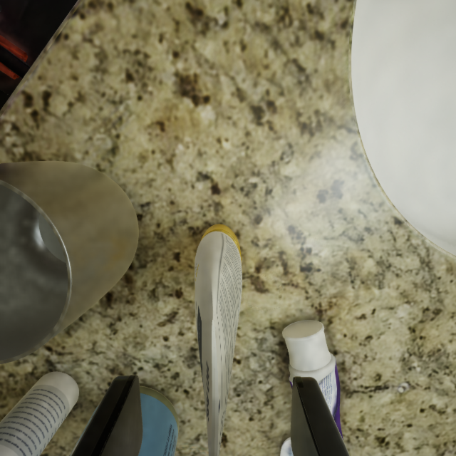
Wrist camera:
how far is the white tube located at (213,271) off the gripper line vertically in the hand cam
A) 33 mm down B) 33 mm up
B

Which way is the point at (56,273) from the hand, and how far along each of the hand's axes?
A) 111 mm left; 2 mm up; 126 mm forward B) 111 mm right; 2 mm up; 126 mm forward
A

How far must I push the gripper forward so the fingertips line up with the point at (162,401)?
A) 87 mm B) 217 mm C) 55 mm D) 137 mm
D

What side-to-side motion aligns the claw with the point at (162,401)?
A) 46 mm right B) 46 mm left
B

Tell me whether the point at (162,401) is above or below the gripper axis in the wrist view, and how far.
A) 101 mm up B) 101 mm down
B

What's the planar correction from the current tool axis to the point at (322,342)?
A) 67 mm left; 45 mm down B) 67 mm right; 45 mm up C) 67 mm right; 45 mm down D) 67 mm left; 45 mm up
C

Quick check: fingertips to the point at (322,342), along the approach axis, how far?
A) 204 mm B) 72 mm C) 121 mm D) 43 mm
C

